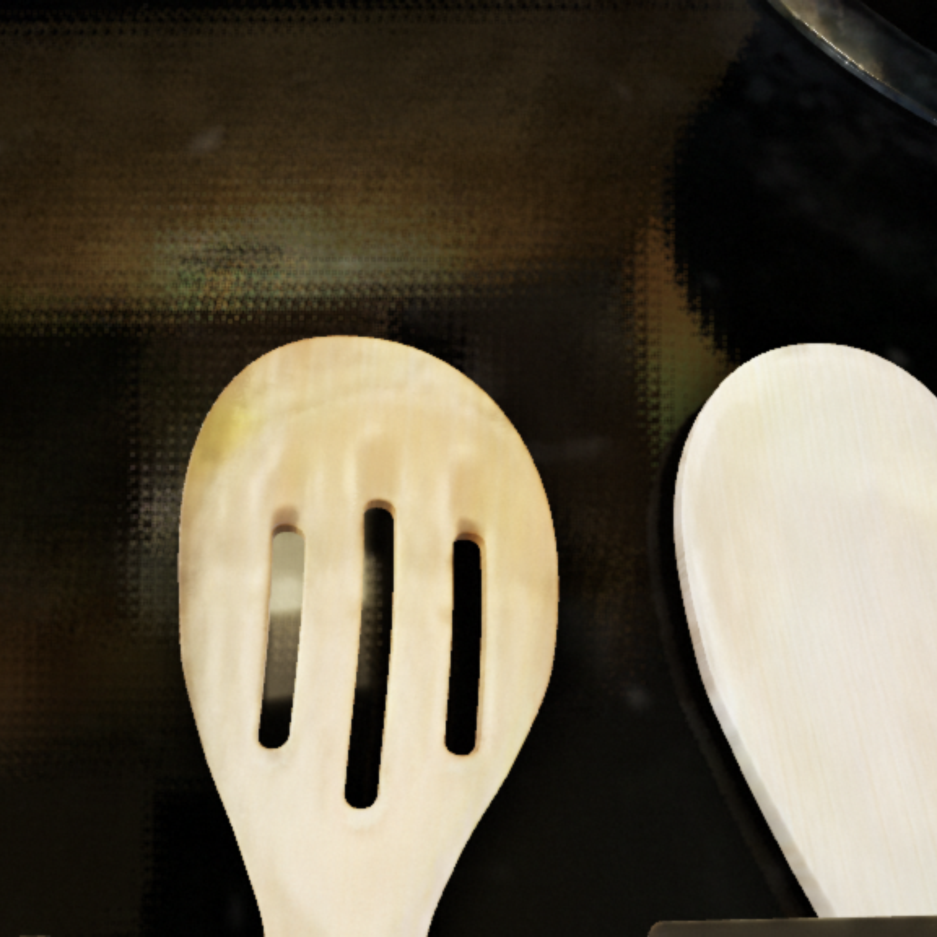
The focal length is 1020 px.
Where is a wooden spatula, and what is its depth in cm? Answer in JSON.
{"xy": [366, 430], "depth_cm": 16.7}
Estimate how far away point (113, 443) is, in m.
0.186
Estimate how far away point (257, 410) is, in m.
0.167
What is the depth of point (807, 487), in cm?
18.1
